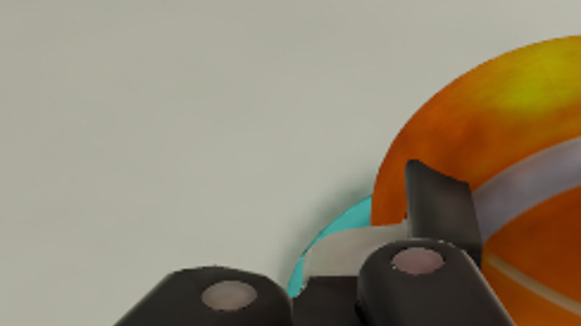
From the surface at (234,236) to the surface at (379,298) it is 8.6 inches.
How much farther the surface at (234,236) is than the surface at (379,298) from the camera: 8.5 inches.
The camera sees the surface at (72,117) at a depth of 12.5 inches.
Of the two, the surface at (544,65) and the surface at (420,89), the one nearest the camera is the surface at (544,65).
